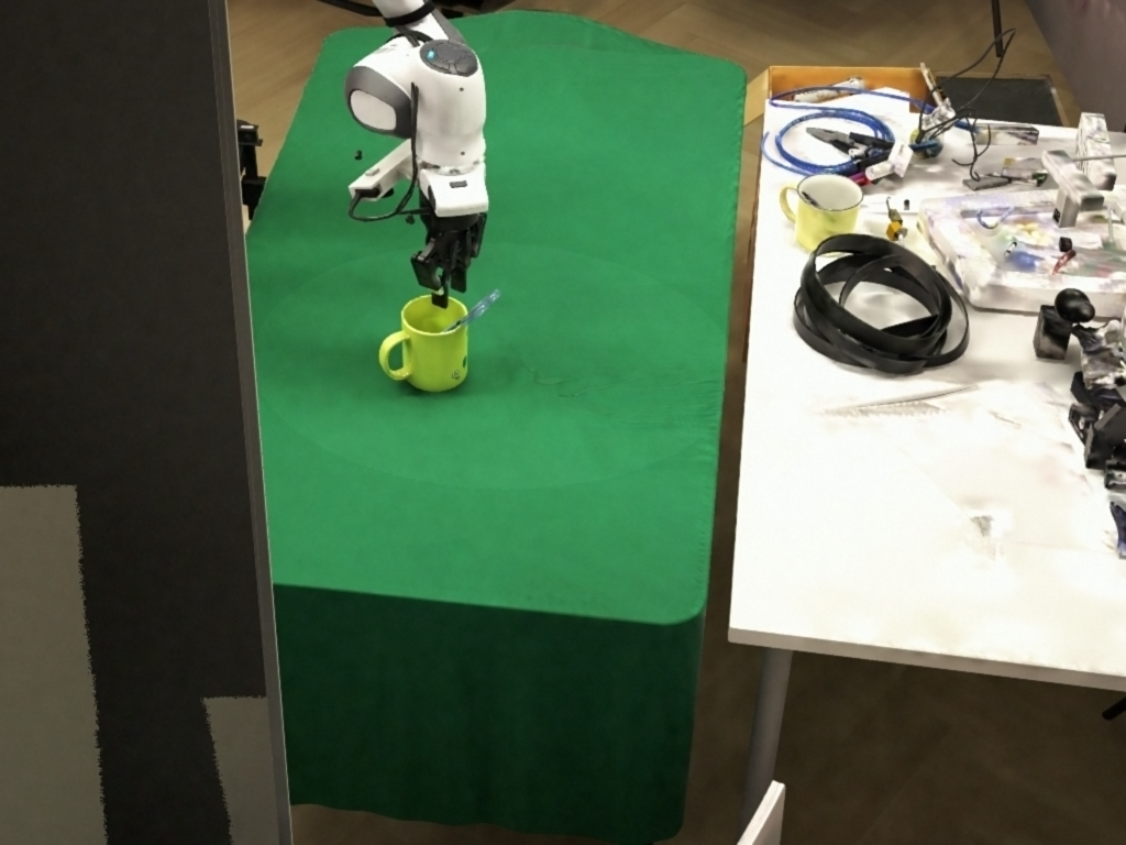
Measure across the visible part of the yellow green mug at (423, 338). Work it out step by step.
Real span ≈ 12.1 cm
Opposite edges: (422, 389), (424, 296)
Span in pixels = √((424 - 422)² + (389 - 296)²) = 93 px
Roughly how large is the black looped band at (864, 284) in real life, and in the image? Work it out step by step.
Real span ≈ 21.6 cm
Opposite edges: (809, 257), (947, 326)
Span in pixels = √((947 - 809)² + (326 - 257)²) = 154 px
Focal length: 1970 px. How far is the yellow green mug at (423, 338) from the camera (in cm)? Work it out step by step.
Distance = focal length · real span / span in pixels = 1970 · 12.1 / 93 = 256.3 cm
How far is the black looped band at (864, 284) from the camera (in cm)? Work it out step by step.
Distance = focal length · real span / span in pixels = 1970 · 21.6 / 154 = 276.3 cm
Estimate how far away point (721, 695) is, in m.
3.171
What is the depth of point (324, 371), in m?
2.594
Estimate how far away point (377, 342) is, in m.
2.643
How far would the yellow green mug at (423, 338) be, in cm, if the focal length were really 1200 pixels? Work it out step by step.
Distance = focal length · real span / span in pixels = 1200 · 12.1 / 93 = 156.1 cm
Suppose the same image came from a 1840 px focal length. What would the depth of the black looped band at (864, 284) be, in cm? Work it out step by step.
Distance = focal length · real span / span in pixels = 1840 · 21.6 / 154 = 258.1 cm
